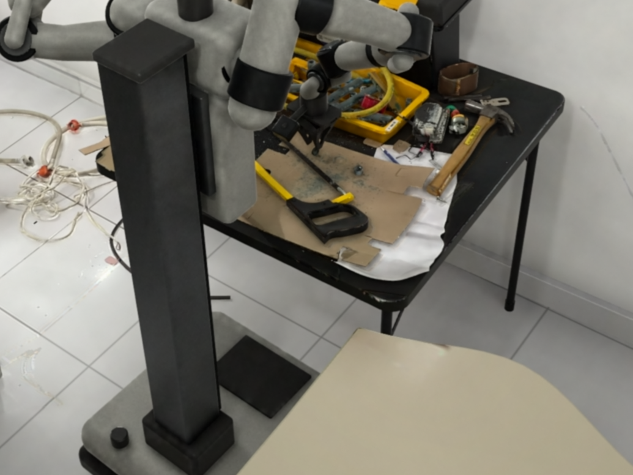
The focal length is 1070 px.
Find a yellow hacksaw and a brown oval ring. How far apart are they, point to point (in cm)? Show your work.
Yellow hacksaw: pixel (342, 228), depth ~ 207.1 cm
Brown oval ring: pixel (458, 81), depth ~ 239.9 cm
Gap in the image plane ~ 41.8 cm
Depth gap = 239.9 - 207.1 = 32.8 cm
Total distance = sqrt(gap in the image plane**2 + depth gap**2) = sqrt(41.8**2 + 32.8**2) = 53.1 cm
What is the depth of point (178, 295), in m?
1.957
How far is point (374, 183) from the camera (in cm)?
219.8
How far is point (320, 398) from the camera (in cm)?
150.4
